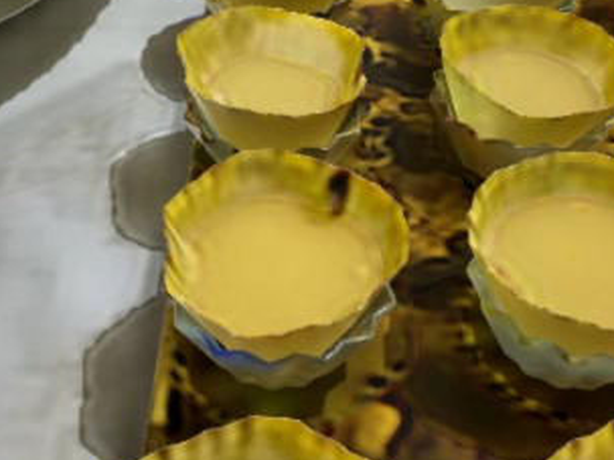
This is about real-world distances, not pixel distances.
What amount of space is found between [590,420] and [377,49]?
11.5cm

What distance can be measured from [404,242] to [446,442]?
3.3 cm

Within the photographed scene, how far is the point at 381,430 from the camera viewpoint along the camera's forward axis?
155 mm

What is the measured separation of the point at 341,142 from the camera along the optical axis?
0.189 metres

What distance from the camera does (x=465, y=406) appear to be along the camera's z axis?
15.9 cm

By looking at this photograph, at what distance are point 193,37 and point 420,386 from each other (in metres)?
0.087

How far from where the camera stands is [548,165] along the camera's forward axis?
0.556 ft

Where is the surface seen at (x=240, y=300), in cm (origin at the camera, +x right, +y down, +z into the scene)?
(-1.1, 1.1, 15.1)

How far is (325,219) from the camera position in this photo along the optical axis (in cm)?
16.6

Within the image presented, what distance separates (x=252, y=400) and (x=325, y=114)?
54mm

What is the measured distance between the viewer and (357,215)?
0.165 metres

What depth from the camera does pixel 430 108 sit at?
0.221 meters

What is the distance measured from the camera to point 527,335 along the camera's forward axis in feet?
0.509

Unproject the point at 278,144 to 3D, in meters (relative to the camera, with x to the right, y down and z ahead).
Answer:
(-0.006, -0.017, 0.185)

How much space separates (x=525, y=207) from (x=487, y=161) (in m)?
0.028

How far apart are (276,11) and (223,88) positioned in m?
0.021

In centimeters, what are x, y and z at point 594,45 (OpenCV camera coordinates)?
(6.0, -3.9, 20.2)

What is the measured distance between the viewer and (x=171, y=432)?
0.151 meters
